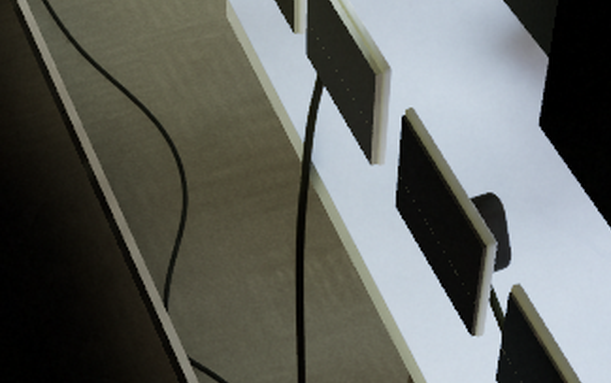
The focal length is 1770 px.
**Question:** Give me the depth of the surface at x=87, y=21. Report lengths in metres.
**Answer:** 2.5 m

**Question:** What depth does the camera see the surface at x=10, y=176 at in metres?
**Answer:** 2.3 m

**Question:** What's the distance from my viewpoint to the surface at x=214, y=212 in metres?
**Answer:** 2.3 m

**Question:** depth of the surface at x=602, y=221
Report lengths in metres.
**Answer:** 1.3 m

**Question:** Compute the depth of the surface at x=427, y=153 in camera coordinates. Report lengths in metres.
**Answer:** 1.0 m

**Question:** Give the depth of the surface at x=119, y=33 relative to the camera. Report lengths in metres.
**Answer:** 2.5 m

